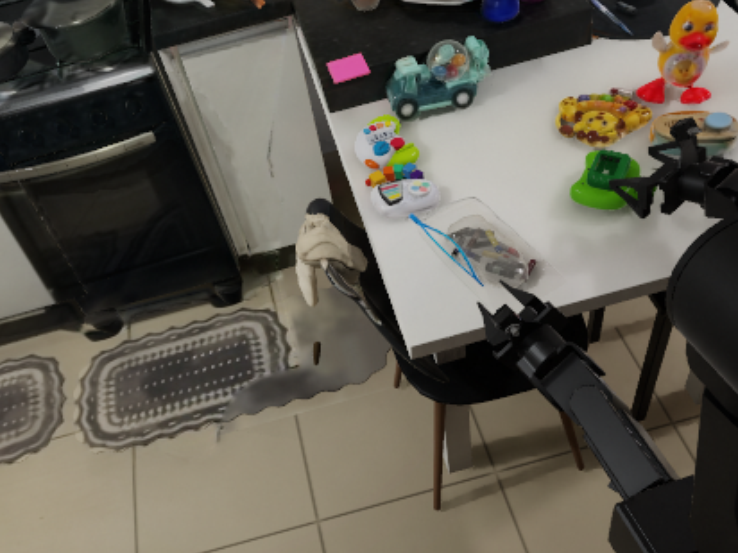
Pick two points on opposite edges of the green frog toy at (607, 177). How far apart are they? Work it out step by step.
Physical size ≈ 10.7 cm
Edge pixels: (593, 207), (620, 152)
Size in the image = √((620 - 593)² + (207 - 152)²) = 61 px
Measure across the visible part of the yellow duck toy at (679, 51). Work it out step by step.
Physical size ≈ 10.2 cm
Edge pixels: (652, 42), (707, 61)
Size in the image = √((707 - 652)² + (61 - 42)²) = 58 px
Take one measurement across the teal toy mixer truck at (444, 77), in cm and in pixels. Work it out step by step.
Physical size ≈ 20.5 cm
Edge pixels: (387, 90), (488, 67)
Size in the image = √((488 - 387)² + (90 - 67)²) = 104 px
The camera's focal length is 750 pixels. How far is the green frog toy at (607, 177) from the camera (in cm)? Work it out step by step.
Distance from the camera = focal length · physical size / size in the image = 750 · 10.7 / 61 = 131.6 cm
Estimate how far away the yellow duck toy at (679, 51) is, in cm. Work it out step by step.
Distance from the camera = focal length · physical size / size in the image = 750 · 10.2 / 58 = 131.9 cm
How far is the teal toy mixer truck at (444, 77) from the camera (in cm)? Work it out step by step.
Distance from the camera = focal length · physical size / size in the image = 750 · 20.5 / 104 = 147.8 cm
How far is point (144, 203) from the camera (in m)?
2.01
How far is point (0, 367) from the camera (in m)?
2.31
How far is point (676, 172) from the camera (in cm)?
111.8
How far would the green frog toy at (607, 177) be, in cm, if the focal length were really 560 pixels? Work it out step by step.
Distance from the camera = focal length · physical size / size in the image = 560 · 10.7 / 61 = 98.2 cm
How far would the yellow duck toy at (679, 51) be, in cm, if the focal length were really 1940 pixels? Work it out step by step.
Distance from the camera = focal length · physical size / size in the image = 1940 · 10.2 / 58 = 341.2 cm
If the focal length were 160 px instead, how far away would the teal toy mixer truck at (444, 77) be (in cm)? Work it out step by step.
Distance from the camera = focal length · physical size / size in the image = 160 · 20.5 / 104 = 31.5 cm
